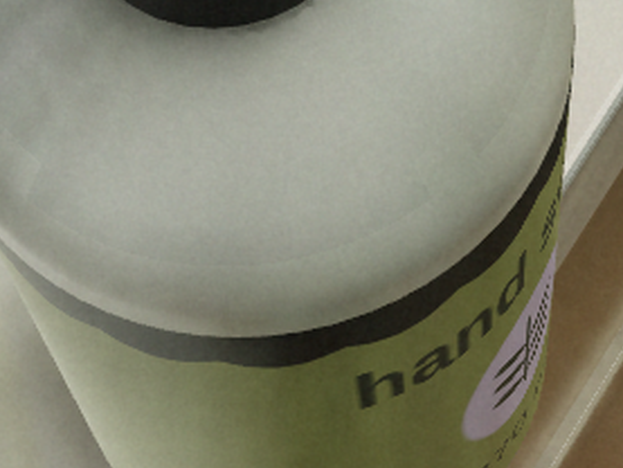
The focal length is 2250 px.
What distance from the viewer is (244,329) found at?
0.23 m

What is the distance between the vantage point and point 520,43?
0.22 meters

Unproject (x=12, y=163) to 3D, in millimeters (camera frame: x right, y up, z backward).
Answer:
(-29, 7, -221)

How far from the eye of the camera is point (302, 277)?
0.717 ft

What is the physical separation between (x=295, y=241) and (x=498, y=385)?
7.0cm

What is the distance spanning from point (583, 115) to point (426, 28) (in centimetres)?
13.5

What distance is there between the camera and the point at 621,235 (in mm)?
522

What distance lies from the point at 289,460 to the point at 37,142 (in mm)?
64

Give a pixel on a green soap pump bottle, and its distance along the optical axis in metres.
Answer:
(185, 91), 0.213 metres

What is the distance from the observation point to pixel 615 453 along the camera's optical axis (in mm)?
699

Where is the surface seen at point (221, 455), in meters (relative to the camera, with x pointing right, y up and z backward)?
(-0.011, -0.026, -0.268)

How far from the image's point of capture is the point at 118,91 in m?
0.21

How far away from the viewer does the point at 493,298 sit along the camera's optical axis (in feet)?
0.81

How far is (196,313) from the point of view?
0.731 feet
